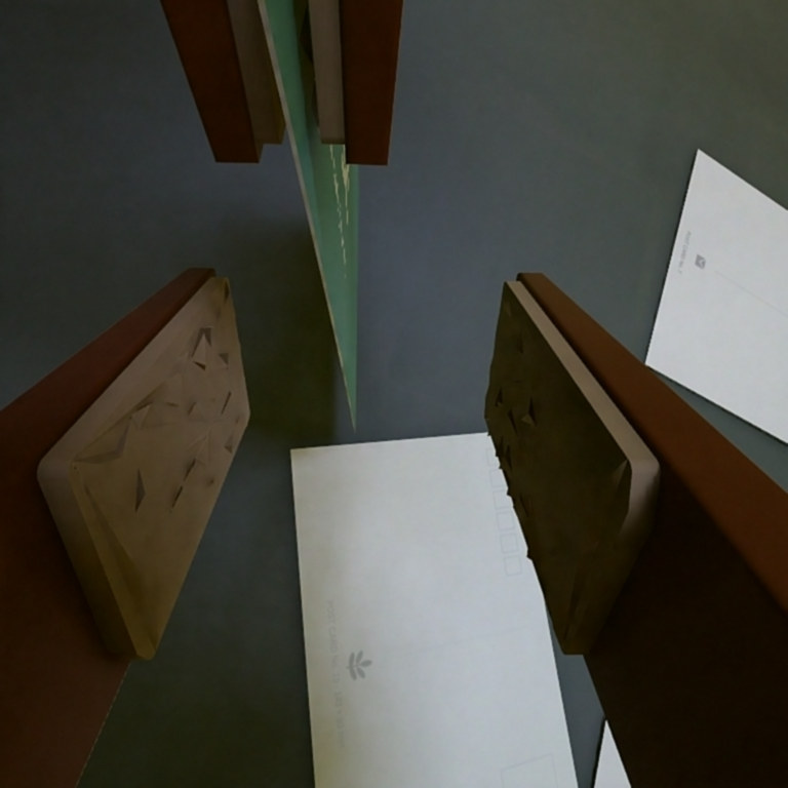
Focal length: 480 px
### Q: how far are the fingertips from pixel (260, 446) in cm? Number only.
11.3

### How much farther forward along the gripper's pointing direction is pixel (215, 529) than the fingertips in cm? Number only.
5.2

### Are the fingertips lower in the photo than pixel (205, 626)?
Nope.

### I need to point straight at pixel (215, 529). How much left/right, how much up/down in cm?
5.5 left; 9.2 down

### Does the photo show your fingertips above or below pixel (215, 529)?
Above.

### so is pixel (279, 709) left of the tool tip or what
Yep.

